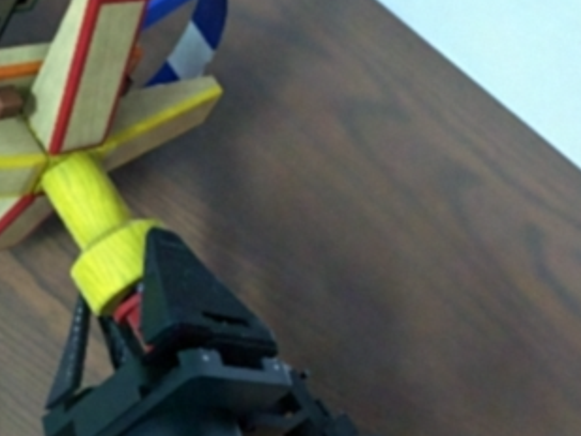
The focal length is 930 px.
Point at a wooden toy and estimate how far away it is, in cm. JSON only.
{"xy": [94, 198], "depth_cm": 47.4}
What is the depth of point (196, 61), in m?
0.594
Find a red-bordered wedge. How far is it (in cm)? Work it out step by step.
Position in the image: (72, 94)
Edges: (49, 50), (127, 74)
Apparent size = sqrt((127 - 49)^2 + (74 - 50)^2) = 82 px
Real size: about 3.8 cm
Depth = focal length * real size / apparent size = 930 * 3.8 / 82 = 43.1 cm
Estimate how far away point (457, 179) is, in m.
0.706
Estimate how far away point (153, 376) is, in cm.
41.1
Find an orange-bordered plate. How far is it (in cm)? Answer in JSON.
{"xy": [17, 68], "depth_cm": 44.9}
